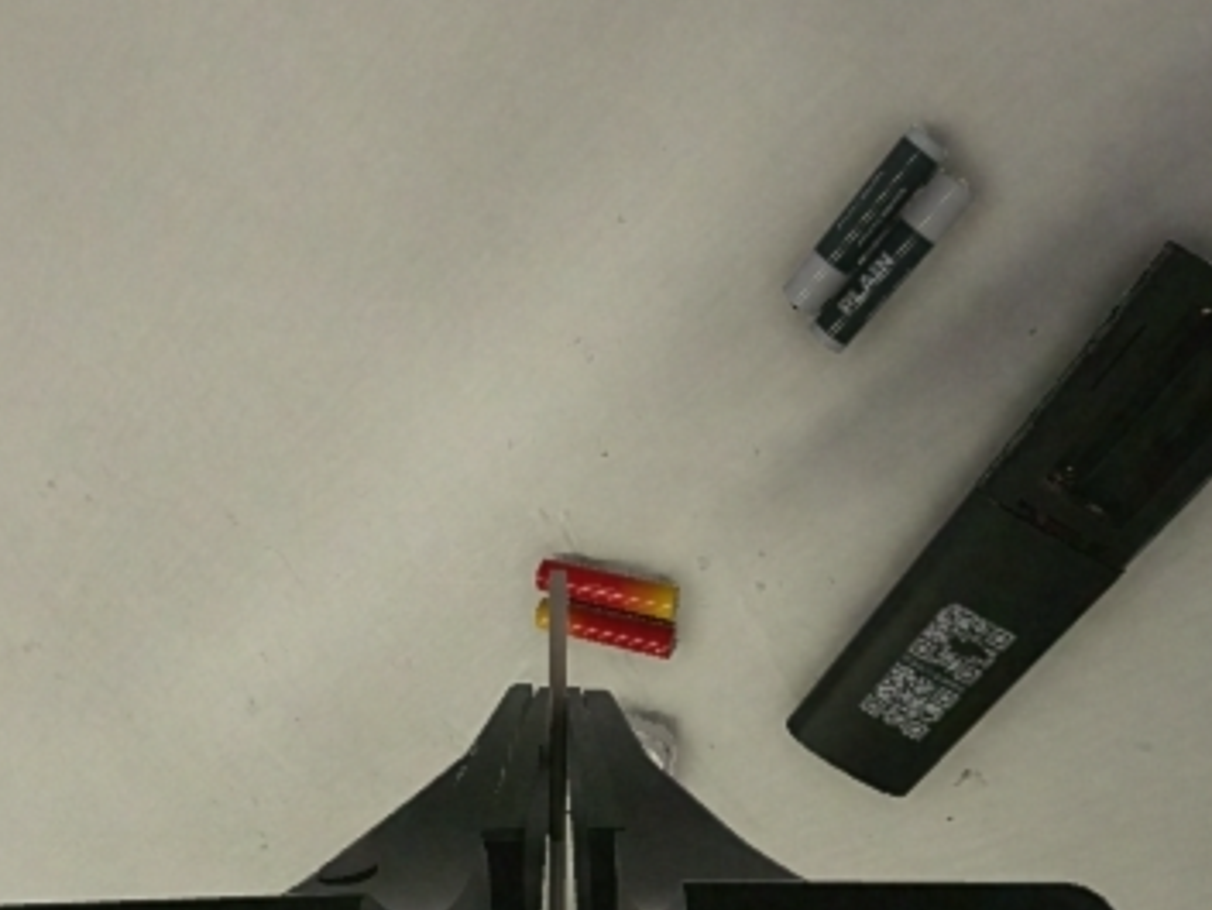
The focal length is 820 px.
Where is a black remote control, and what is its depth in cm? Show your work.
Position in the image: (1155, 410)
Opposite edges: (991, 463), (1118, 579)
Size in the image = √((1118 − 991)² + (579 − 463)²) = 172 px
Physical size ≈ 4.0 cm
Depth = focal length × physical size / size in the image = 820 × 4.0 / 172 = 19.1 cm
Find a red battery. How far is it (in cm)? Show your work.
Position in the image: (609, 592)
Opposite edges: (536, 572), (679, 604)
Size in the image = √((679 − 536)² + (604 − 572)²) = 147 px
Physical size ≈ 4.4 cm
Depth = focal length × physical size / size in the image = 820 × 4.4 / 147 = 24.5 cm
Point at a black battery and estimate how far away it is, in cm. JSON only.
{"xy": [866, 300], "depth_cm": 18.7}
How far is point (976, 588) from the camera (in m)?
0.20
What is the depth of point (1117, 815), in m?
0.23
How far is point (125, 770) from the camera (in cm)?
37.5
